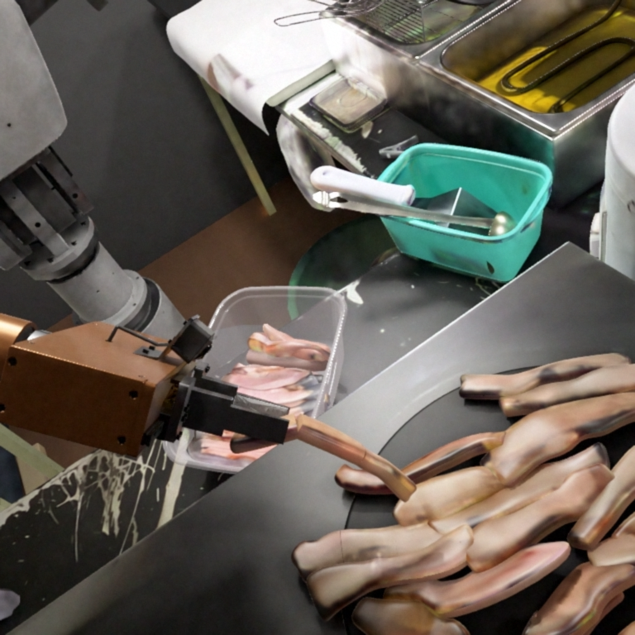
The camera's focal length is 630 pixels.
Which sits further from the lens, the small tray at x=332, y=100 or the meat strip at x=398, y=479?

the small tray

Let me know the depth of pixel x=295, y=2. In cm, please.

~134.1 centimeters

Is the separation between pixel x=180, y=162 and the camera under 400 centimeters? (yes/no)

yes

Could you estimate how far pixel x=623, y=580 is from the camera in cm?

~39.4 centimeters

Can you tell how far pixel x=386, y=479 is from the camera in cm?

~42.4 centimeters

